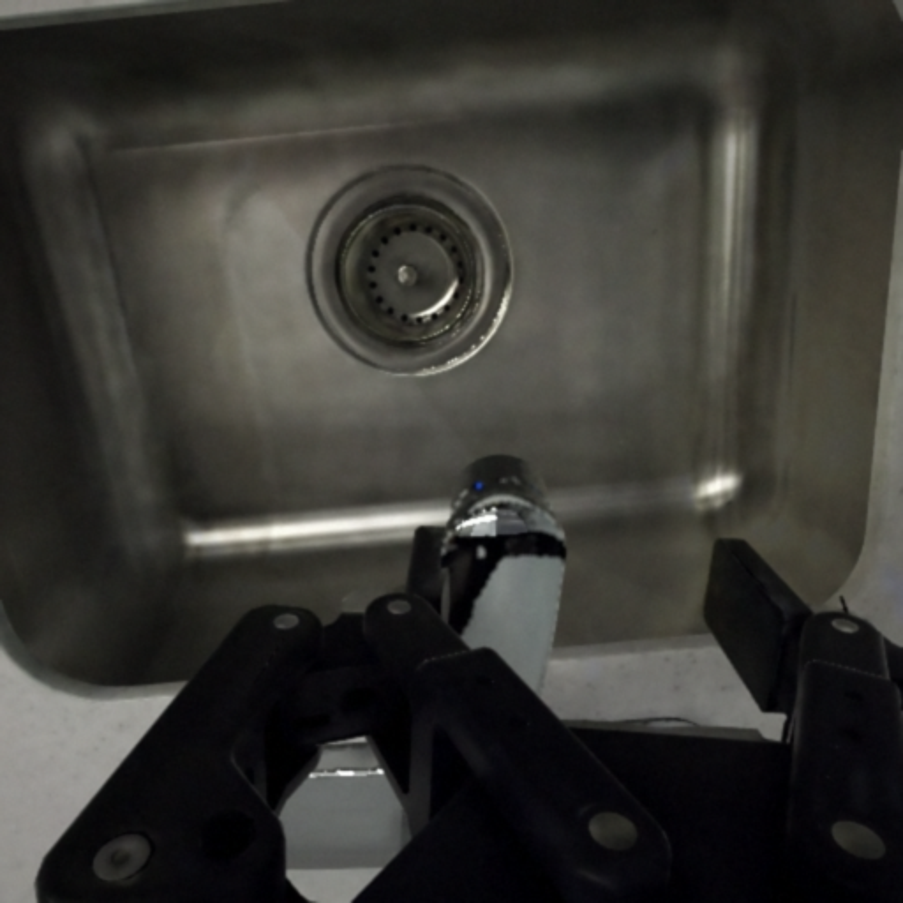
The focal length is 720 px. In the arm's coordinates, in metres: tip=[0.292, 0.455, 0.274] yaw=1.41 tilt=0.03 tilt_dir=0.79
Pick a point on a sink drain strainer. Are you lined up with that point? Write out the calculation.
Sink drain strainer: pixel (411, 263)
Where the gripper would land: (492, 354)
Offset right in the picture ≈ -0.050 m
Offset up in the picture ≈ 0.048 m
Picture right, in the arm's axes = (cos(yaw), sin(yaw)) = (cos(1.41), sin(1.41)) = (0.160, 0.987)
Picture up, in the arm's axes = (-sin(yaw), cos(yaw)) = (-0.987, 0.160)
Move = offset right * picture right + offset up * picture up = -0.050 * (0.160, 0.987) + 0.048 * (-0.987, 0.160) = (-0.055, -0.042) m
Goal = tip + move = (0.292, 0.455) + (-0.055, -0.042) = (0.237, 0.413) m
Distance to move = sqrt((-0.055)^2 + (-0.042)^2) = 0.069 m
Lined up (within 0.02 m)? 0.069 >= 0.02, so no
